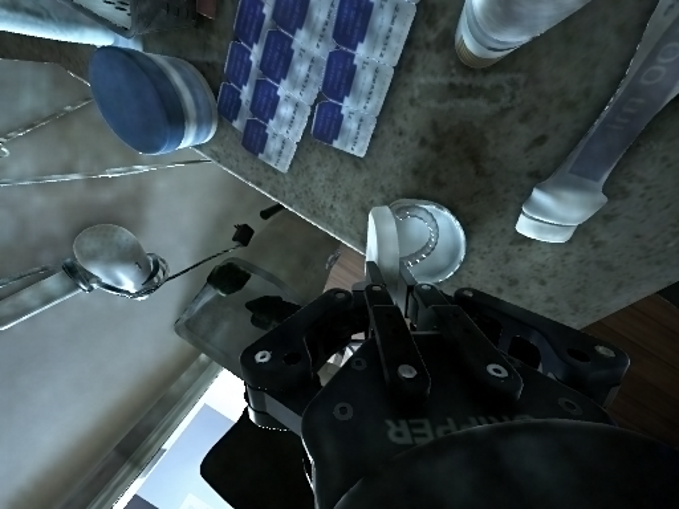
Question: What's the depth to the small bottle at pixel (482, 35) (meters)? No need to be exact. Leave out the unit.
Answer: 0.09

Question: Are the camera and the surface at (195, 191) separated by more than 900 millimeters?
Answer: no

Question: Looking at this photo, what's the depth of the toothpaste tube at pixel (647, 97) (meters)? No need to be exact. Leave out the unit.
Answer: 0.13

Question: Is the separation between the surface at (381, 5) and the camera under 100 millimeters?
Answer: no

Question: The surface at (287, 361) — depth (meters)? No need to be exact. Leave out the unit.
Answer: 0.08

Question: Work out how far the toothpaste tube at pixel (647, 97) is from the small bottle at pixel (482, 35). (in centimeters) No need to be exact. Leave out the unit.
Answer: 11

